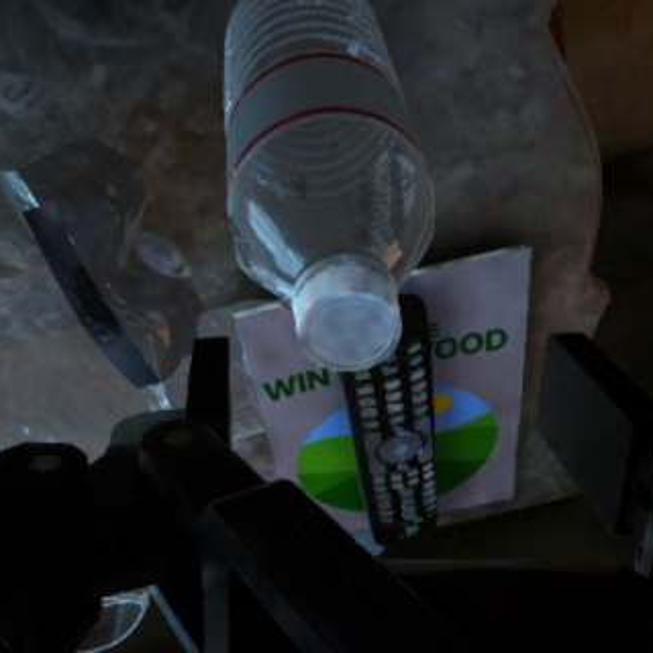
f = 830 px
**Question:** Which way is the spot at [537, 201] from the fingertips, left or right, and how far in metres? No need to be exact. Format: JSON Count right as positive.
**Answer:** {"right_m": 0.13}

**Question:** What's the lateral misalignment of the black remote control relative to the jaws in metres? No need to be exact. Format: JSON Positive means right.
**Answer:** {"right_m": 0.06}

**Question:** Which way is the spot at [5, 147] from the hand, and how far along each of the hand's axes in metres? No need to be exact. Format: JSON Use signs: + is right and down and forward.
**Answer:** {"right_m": -0.14, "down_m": 0.00, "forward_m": 0.24}

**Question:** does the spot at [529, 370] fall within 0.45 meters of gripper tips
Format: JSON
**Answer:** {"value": true}

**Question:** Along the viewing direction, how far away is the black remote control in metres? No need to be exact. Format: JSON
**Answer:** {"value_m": 0.47}

